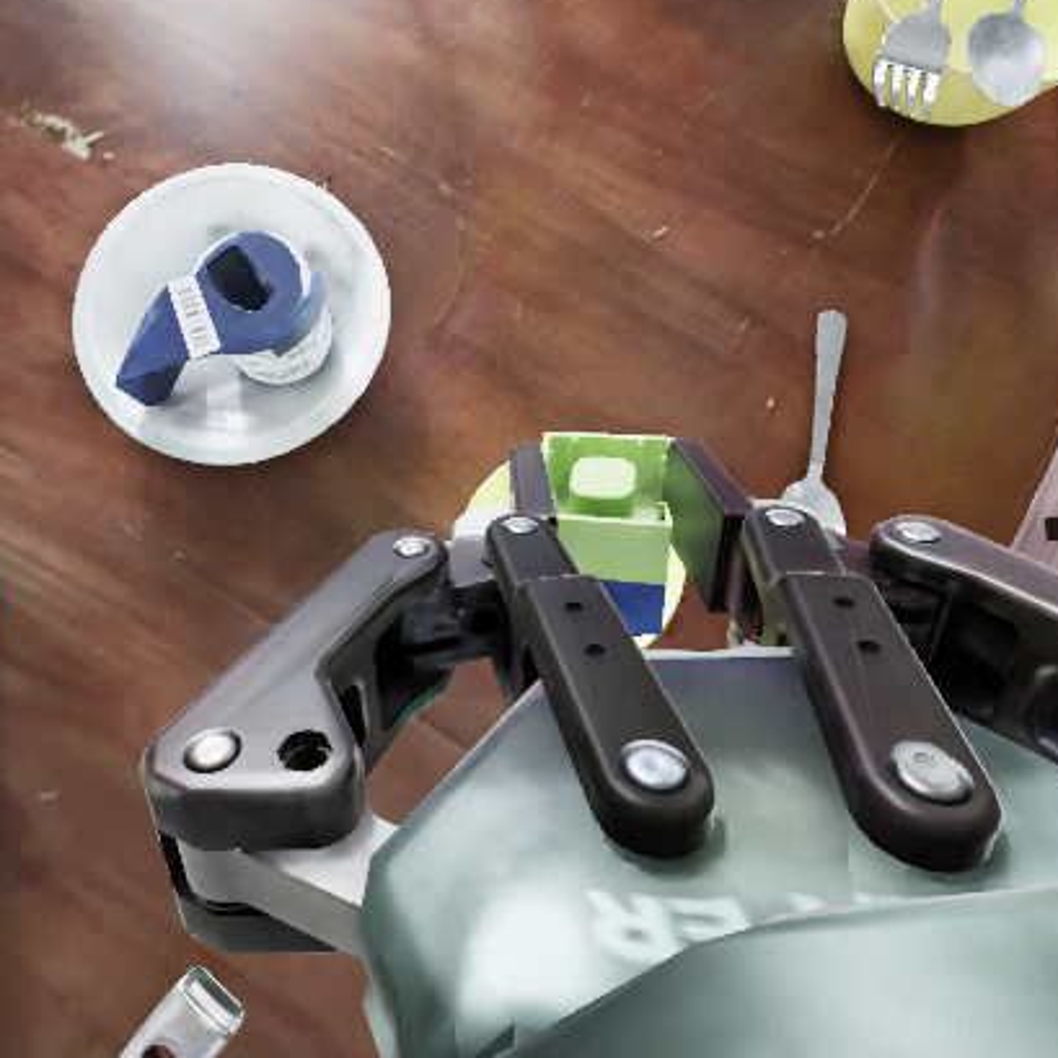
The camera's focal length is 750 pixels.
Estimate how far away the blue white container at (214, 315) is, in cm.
29.9
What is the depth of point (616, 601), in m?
0.182
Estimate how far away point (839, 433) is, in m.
0.344
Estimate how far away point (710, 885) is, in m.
0.068
